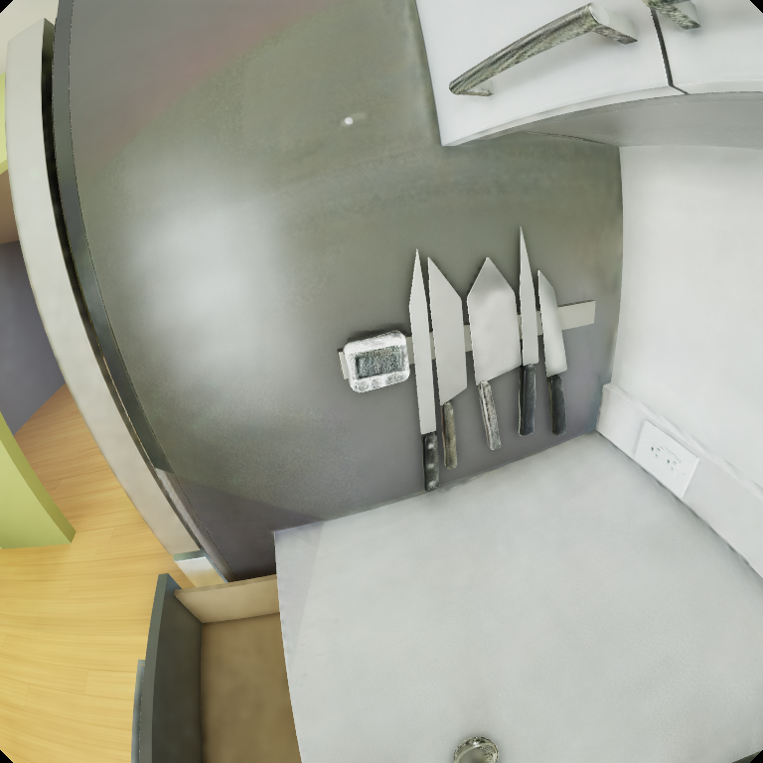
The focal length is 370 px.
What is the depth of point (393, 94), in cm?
32.4
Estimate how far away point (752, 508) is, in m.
0.290
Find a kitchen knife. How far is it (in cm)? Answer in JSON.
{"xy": [421, 364], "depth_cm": 46.2}
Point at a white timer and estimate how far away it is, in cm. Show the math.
Position in the image: (387, 368)
Edge pixels: (346, 368), (407, 353)
Size in the image = √((407 − 346)² + (368 − 353)²) = 63 px
Real size ≈ 7.4 cm
Depth = focal length × real size / size in the image = 370 × 7.4 / 63 = 43.5 cm
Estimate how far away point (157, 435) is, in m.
0.423
